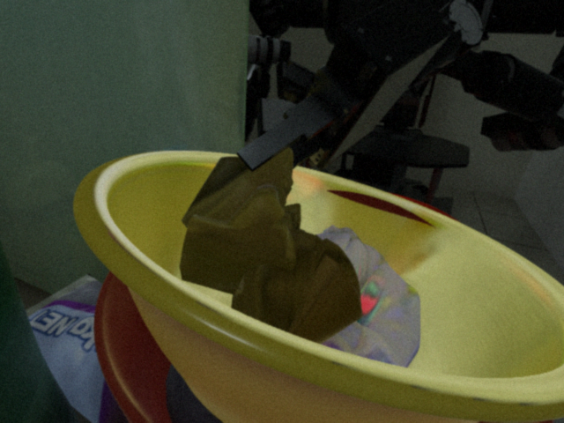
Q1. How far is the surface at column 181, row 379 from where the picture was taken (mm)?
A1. around 227 mm

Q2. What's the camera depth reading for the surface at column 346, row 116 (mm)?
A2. around 229 mm

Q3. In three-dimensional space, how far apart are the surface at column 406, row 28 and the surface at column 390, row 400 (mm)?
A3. around 229 mm

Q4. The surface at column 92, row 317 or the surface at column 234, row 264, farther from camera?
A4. the surface at column 92, row 317

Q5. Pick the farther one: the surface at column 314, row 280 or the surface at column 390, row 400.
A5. the surface at column 314, row 280

